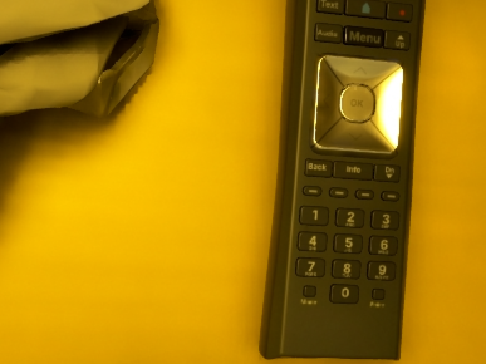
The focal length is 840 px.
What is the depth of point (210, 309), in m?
0.319
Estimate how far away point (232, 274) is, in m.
0.320
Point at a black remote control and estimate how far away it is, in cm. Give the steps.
Pixel: (354, 207)
Endpoints: (280, 122), (415, 132)
Size in pixels = √((415 − 280)² + (132 − 122)²) = 135 px
Actual size ≈ 5.0 cm
Distance from the camera = focal length × actual size / size in pixels = 840 × 5.0 / 135 = 31.1 cm
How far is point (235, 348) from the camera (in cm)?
32.1
